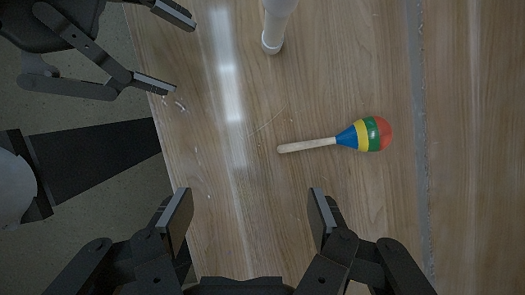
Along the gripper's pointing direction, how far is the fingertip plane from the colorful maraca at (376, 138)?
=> about 211mm
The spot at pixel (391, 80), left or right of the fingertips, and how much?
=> right: 232mm
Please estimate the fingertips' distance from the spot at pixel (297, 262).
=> about 388mm
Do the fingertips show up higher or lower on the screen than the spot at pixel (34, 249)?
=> higher
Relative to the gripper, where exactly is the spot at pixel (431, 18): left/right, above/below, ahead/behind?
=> right: 286mm; up: 132mm; forward: 310mm
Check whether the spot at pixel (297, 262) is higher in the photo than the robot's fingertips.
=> no
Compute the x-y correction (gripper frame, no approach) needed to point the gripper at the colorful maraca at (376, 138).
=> right: 186mm; down: 42mm
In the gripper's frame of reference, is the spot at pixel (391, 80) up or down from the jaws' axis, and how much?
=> up: 35mm
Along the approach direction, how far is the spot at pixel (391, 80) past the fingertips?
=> about 289mm
